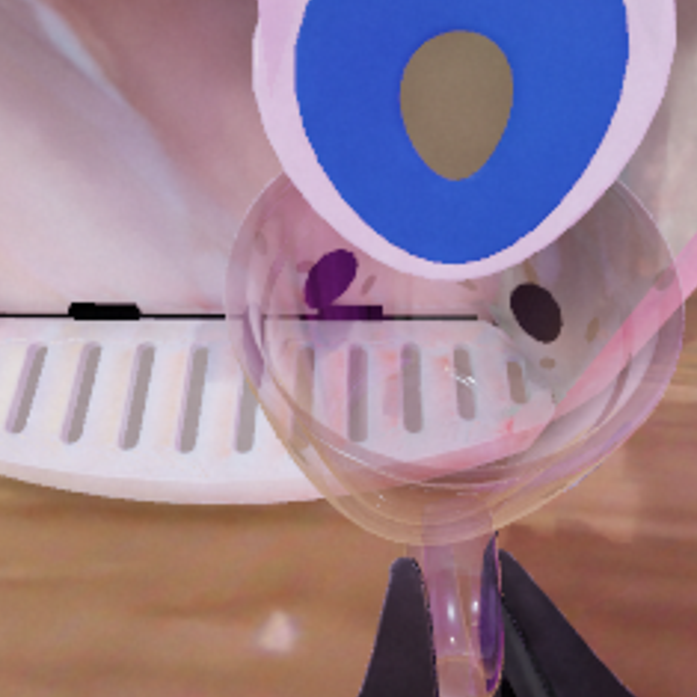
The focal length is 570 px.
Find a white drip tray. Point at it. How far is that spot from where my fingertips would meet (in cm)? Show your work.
Where the fingertips would meet: at (449, 578), depth ≈ 9.8 cm
White drip tray: at (28, 404), depth ≈ 18.2 cm
Forward = object depth − fingertip depth = 18.2 − 9.8 = 8.4 cm
Right of the fingertips ≈ -12.4 cm
Down from the fingertips ≈ -2.7 cm
Straight-line distance = √(forward² + right² + down²) = √(8.4² + (-12.4)² + (-2.7)²) = 15.2 cm
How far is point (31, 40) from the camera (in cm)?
10.8
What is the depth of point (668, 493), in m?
0.193
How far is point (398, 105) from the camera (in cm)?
6.8
